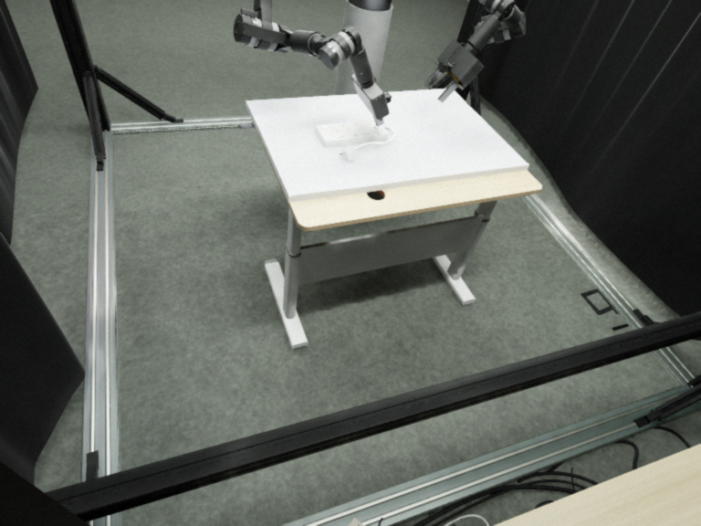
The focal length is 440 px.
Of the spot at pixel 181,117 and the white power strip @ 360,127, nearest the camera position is the white power strip @ 360,127.
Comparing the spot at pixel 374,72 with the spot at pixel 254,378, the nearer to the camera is the spot at pixel 254,378.
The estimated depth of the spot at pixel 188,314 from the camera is 1.6 metres.
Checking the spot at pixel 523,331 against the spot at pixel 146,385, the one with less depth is the spot at pixel 146,385.
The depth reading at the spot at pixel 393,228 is 2.1 metres.
